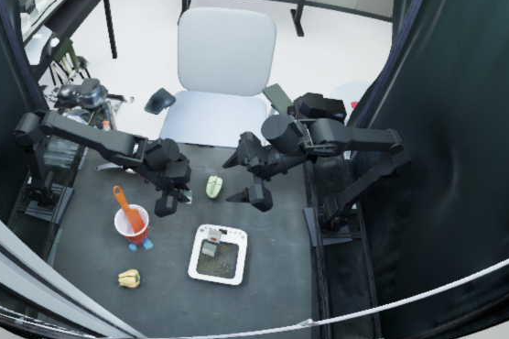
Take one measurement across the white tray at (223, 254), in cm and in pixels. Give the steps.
Physical size ≈ 15.3 cm
Edges: (193, 250), (245, 258)
Size in pixels = √((245 − 193)² + (258 − 250)²) = 53 px
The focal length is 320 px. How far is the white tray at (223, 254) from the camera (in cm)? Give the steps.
Distance from the camera = focal length × physical size ÷ size in pixels = 320 × 15.3 ÷ 53 = 92.4 cm
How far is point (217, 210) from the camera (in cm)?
101.8
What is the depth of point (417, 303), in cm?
62.7
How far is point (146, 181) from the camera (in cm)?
79.2
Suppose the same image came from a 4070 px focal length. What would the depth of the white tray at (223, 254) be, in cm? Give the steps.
Distance from the camera = focal length × physical size ÷ size in pixels = 4070 × 15.3 ÷ 53 = 1174.9 cm
